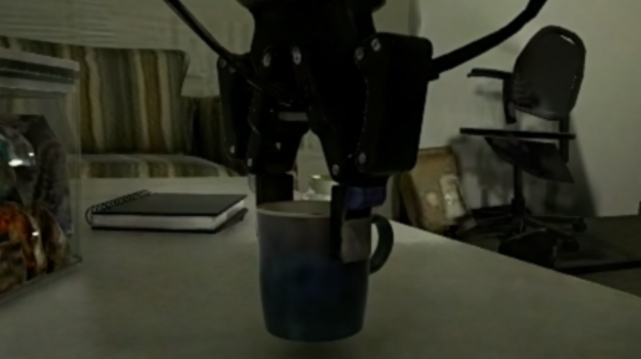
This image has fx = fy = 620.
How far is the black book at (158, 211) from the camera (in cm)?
75.7
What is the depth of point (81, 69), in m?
1.881
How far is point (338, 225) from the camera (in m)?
0.294
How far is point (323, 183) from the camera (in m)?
0.659
